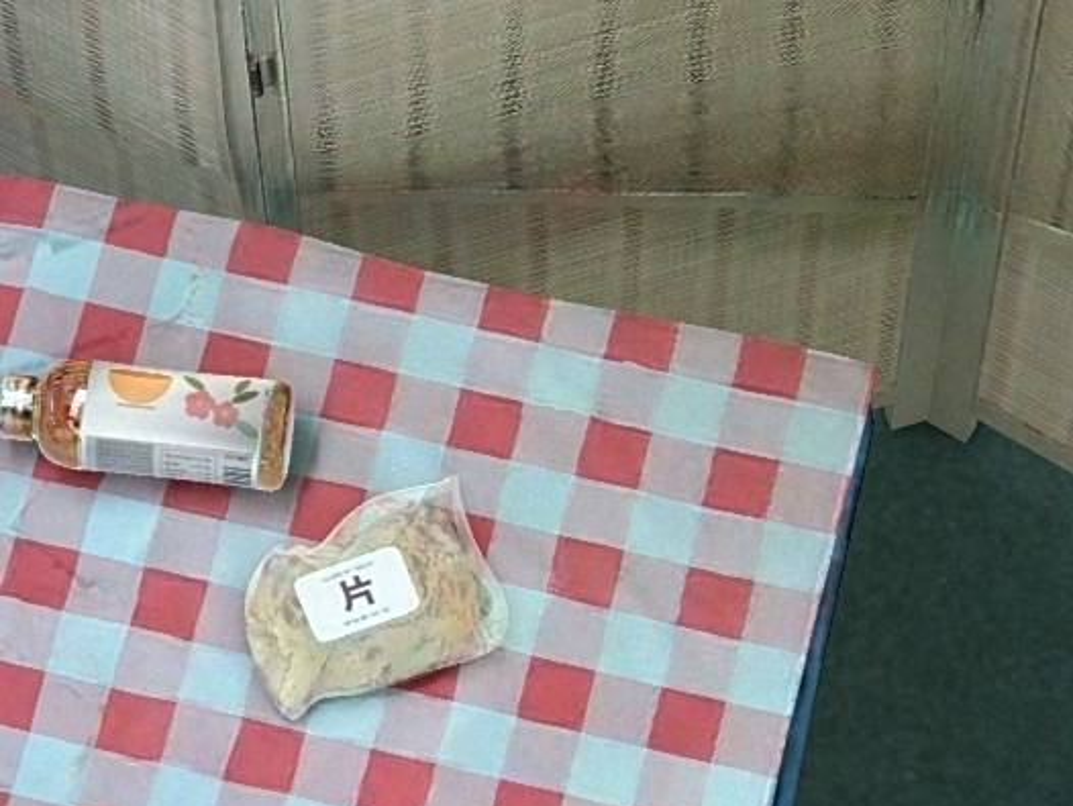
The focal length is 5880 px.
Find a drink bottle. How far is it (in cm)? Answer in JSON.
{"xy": [109, 423], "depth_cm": 347.5}
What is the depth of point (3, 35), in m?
3.662
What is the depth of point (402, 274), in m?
3.581
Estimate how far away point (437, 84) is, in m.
3.611
